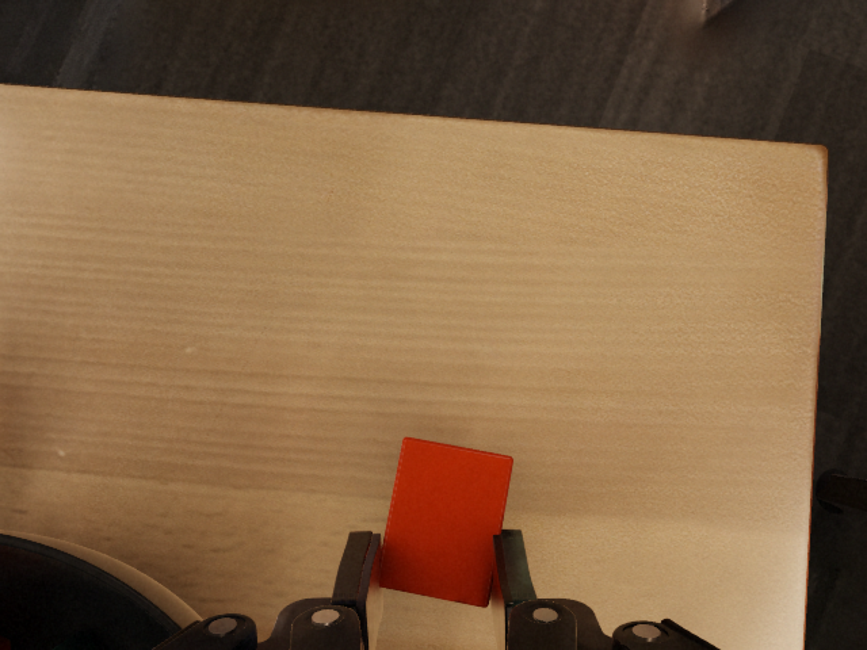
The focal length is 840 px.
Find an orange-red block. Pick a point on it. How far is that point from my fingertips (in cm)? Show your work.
Where the fingertips would meet: pixel (437, 559), depth ≈ 20.9 cm
Orange-red block: pixel (426, 535), depth ≈ 20.0 cm
Forward = object depth - fingertip depth = 20.0 - 20.9 = -0.9 cm
Right of the fingertips ≈ -0.3 cm
Down from the fingertips ≈ -0.8 cm
Straight-line distance = sqrt(forward^2 + right^2 + down^2) = sqrt((-0.9)^2 + (-0.3)^2 + (-0.8)^2) = 1.2 cm
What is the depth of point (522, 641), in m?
0.154
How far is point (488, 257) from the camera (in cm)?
26.6
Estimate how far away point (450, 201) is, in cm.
26.8
